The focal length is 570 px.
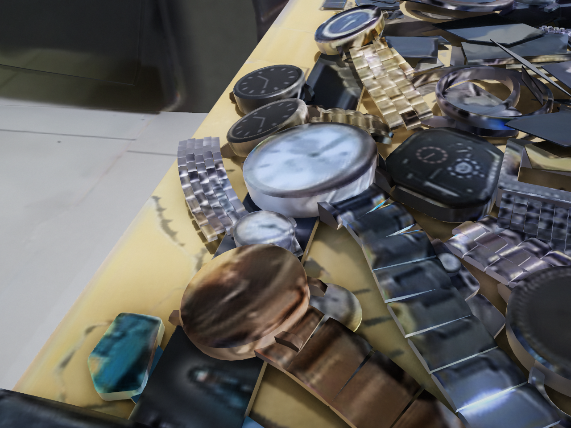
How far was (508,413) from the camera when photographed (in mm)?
134

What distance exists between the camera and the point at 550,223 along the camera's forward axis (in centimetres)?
18.5

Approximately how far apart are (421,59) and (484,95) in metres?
0.055

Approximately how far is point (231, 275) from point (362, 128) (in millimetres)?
98

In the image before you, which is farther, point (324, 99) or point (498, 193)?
point (324, 99)

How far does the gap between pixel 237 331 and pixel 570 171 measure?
12.9cm

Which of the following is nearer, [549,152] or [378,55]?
[549,152]

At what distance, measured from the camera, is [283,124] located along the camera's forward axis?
220mm

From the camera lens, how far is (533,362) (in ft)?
0.478

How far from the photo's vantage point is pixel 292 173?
194 mm

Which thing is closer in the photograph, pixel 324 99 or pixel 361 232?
pixel 361 232

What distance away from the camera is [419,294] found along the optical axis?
16.4 cm

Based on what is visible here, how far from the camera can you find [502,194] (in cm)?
19.6

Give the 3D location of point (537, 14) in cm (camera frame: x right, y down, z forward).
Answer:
(14.9, -11.8, 33.7)

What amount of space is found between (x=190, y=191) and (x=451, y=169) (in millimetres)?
97

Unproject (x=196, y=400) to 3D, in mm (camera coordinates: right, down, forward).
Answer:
(-23, 47, 144)

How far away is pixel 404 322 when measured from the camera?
0.509 feet
